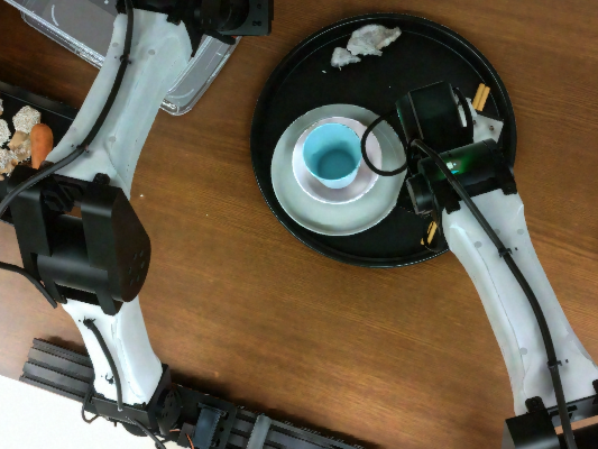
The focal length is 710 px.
The blue cup near (329, 143) is less than 70 in from camera, true?
[a] No
[b] Yes
[b]
How far is it from the blue cup near (329, 143) over to the crumpled tissue near (375, 42)?
[a] 3.6 in
[b] 6.5 in
[c] 11.6 in
[d] 2.0 in
[b]
The spot at pixel (12, 148) and the spot at pixel (299, 377): distance?
[a] 21.0 in
[b] 3.2 in
[c] 6.0 in
[d] 11.3 in
[a]
